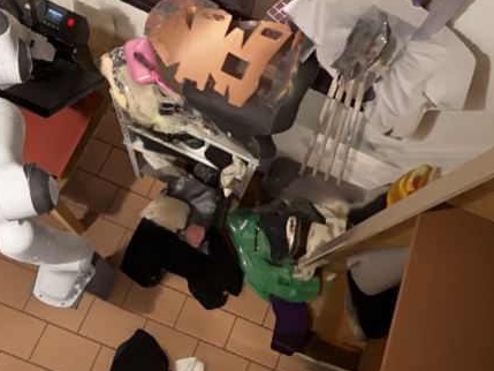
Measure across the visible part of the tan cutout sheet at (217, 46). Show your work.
Real size ~ 36.8 cm
Opposite edges: (162, 24), (264, 66)
Size in pixels = sqrt((264 - 162)**2 + (66 - 24)**2) = 110 px
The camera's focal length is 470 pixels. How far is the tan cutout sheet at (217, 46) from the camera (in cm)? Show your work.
Distance = focal length * real size / size in pixels = 470 * 36.8 / 110 = 157.2 cm
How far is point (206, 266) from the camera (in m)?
2.381
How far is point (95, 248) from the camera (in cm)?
243.7
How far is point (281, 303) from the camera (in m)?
2.480
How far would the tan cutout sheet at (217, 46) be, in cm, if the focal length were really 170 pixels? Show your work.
Distance = focal length * real size / size in pixels = 170 * 36.8 / 110 = 56.9 cm
